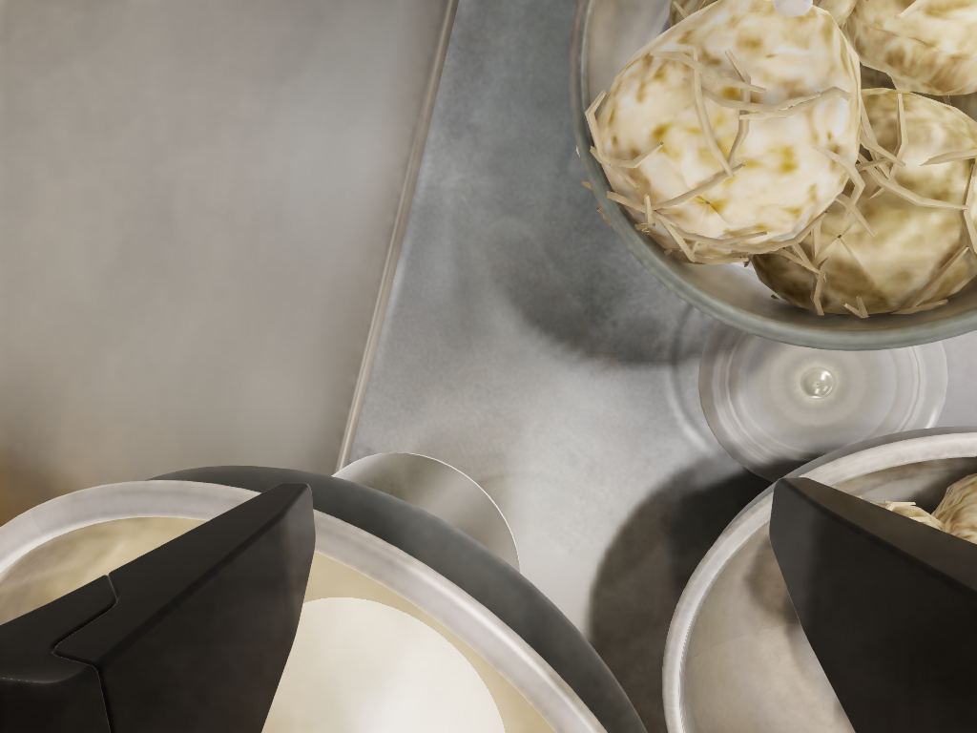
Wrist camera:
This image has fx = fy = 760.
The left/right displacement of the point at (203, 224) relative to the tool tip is 0.110 m to the left.
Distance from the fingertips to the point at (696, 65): 0.144 m.
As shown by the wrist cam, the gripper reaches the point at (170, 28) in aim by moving up.
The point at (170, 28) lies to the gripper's left.
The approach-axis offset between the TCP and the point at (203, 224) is 0.177 m.
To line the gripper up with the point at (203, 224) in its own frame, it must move 0.018 m up.
